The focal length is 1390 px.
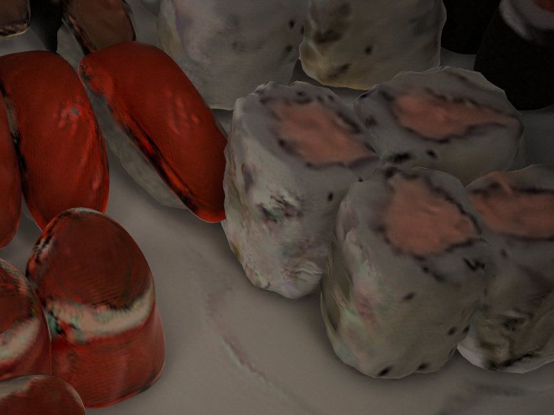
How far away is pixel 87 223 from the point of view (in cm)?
32.8

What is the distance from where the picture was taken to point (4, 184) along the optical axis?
35.4 cm

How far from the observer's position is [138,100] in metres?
0.374

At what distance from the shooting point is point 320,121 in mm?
358

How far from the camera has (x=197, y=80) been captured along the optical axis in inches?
15.89

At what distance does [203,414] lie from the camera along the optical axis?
0.339m

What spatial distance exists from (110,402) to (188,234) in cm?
6.1

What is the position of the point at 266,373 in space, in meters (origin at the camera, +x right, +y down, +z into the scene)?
(-0.003, 0.042, 0.351)

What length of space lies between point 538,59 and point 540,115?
0.023 metres

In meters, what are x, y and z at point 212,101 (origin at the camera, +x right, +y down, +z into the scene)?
(-0.019, -0.031, 0.409)

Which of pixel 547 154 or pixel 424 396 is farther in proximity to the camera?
pixel 547 154

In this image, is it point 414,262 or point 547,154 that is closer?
point 414,262

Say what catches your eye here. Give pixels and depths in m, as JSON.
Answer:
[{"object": "salmon nigiri", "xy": [136, 93], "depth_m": 0.376}, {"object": "sushi roll", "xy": [415, 250], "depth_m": 0.332}, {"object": "salmon sushi", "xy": [78, 275], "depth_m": 0.321}]

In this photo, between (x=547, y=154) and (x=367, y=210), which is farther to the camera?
(x=547, y=154)

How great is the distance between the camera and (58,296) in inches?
12.52

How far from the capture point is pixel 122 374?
12.95 inches

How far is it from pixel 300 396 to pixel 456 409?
0.040m

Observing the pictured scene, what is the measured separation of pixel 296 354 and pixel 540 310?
6.2 centimetres
